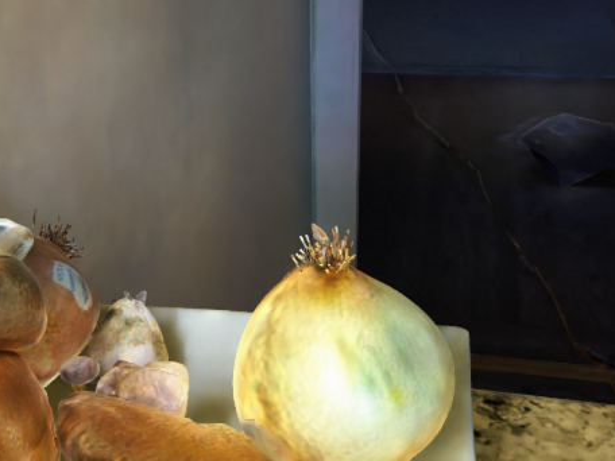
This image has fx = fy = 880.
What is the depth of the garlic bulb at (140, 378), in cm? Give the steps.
Physical size ≈ 3.4 cm
Edge pixels: (109, 369), (187, 392)
Size in pixels = √((187 - 109)² + (392 - 369)²) = 81 px
Depth = focal length × physical size / size in pixels = 880 × 3.4 / 81 = 36.9 cm
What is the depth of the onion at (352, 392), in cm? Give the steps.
Physical size ≈ 8.0 cm
Edge pixels: (264, 296), (412, 457)
Size in pixels = √((412 - 264)² + (457 - 296)²) = 219 px
Depth = focal length × physical size / size in pixels = 880 × 8.0 / 219 = 32.1 cm
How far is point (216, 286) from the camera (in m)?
1.114
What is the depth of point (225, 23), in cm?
107.9
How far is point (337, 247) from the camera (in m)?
0.341
